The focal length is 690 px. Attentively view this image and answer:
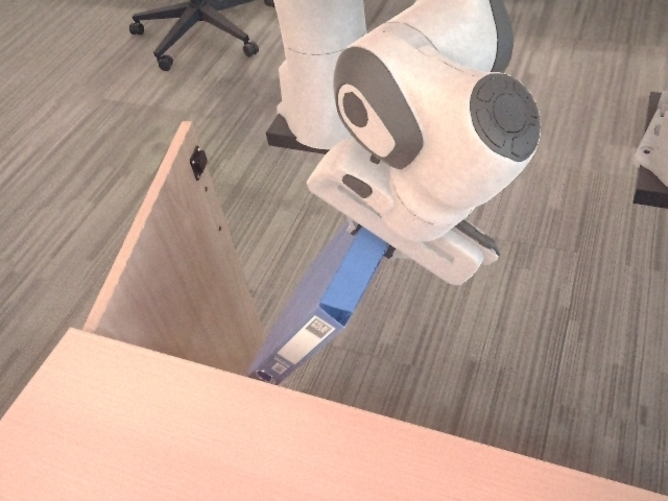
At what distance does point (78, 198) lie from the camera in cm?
237.0

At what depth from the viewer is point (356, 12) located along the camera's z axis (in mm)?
846

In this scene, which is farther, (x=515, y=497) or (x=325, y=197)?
(x=325, y=197)

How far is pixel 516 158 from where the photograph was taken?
53.2 cm

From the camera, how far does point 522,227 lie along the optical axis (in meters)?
2.034

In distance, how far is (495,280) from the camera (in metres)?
1.913

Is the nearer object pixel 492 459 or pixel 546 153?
pixel 492 459

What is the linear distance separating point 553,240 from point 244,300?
3.334ft

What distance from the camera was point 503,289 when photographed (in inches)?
74.30

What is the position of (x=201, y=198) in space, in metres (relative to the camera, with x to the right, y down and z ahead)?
(-0.221, -0.087, 1.155)

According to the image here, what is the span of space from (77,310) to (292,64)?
1393mm

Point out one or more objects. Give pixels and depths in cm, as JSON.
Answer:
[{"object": "blue folder", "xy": [333, 273], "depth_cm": 74.5}]

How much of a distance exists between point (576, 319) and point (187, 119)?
1.593 meters

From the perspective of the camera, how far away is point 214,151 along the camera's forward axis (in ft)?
8.053

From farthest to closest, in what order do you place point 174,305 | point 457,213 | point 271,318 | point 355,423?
point 271,318
point 174,305
point 355,423
point 457,213

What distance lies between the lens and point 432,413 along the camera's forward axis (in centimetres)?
166.2

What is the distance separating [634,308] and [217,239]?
3.786 ft

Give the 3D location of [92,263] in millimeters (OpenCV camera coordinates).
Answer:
(-753, 41, 2150)
